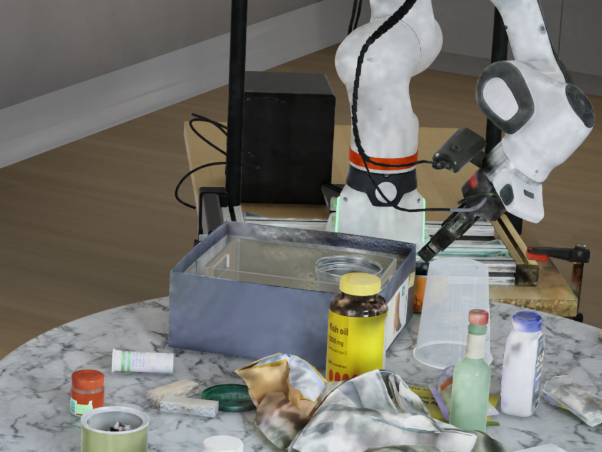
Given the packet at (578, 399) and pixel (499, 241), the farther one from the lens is pixel (499, 241).
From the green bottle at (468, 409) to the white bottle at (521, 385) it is 0.4 ft.
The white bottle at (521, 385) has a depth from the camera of 9.5 ft.
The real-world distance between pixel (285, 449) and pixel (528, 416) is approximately 1.2 ft.
